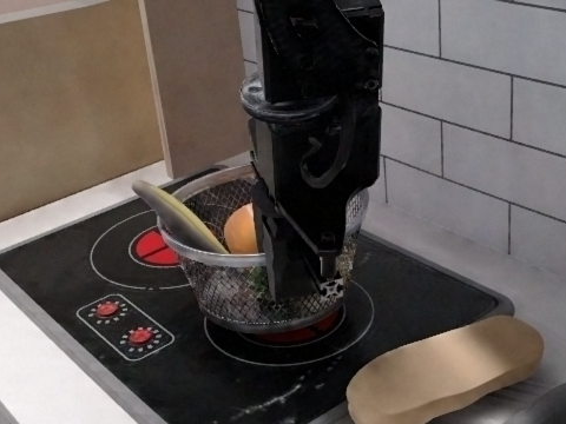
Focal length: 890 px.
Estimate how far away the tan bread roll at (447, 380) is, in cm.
38.3
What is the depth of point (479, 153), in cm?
50.5
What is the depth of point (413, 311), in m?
0.468
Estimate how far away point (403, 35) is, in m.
0.519
